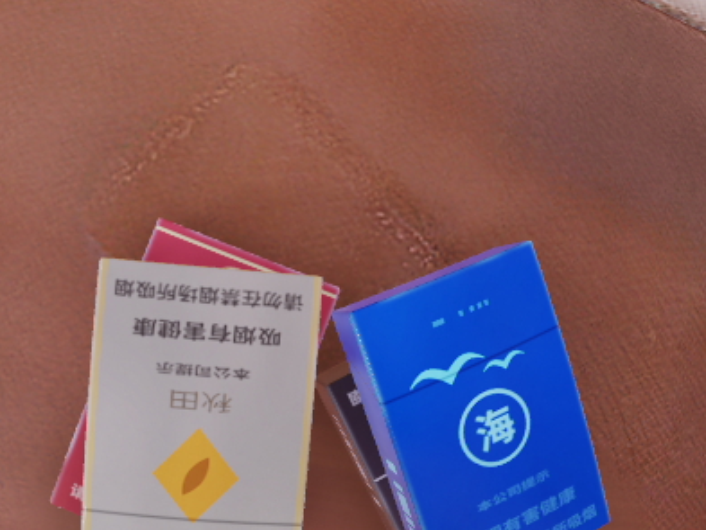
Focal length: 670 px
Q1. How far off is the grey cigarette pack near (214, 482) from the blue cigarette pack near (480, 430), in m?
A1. As the crow flies, the blue cigarette pack near (480, 430) to the grey cigarette pack near (214, 482) is 0.070 m.

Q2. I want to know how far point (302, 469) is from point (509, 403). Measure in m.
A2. Measured point to point, point (302, 469) and point (509, 403) are 0.058 m apart.

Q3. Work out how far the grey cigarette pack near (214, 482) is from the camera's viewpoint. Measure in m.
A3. Seen from the camera, the grey cigarette pack near (214, 482) lies at a depth of 0.157 m.

